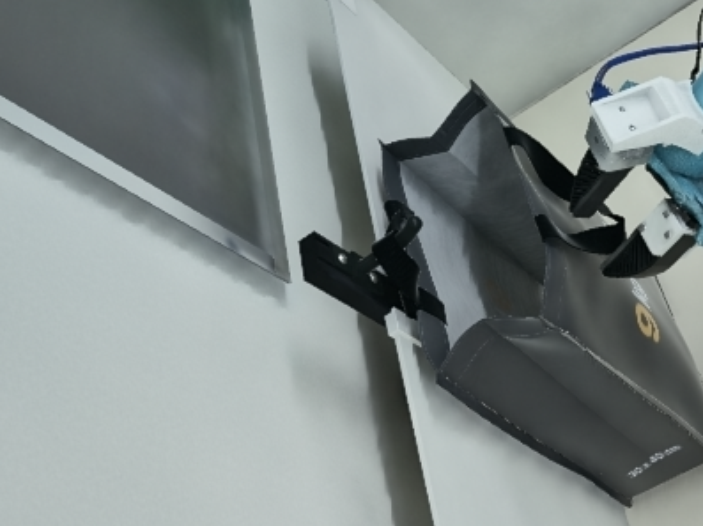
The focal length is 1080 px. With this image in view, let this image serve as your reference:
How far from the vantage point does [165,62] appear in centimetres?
106.9

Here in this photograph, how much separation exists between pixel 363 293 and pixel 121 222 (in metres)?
0.212

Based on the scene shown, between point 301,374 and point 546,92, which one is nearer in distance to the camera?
point 301,374

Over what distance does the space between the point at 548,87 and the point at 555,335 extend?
2.315 ft

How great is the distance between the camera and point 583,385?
0.982 meters

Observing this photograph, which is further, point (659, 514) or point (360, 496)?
point (659, 514)

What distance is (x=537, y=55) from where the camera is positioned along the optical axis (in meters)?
1.468

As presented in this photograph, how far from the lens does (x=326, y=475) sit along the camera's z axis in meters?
0.966

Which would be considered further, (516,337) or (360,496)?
(360,496)

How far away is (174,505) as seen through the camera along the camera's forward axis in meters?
0.795

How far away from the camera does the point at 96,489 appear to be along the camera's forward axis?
744mm

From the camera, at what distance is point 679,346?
3.606 ft

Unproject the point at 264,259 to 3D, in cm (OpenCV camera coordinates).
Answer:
(-8.1, -0.3, 102.3)

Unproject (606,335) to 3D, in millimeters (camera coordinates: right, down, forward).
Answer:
(230, 65, 957)

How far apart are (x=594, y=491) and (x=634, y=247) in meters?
0.368

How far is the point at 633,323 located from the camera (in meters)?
1.009

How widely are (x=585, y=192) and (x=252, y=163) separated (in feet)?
1.141
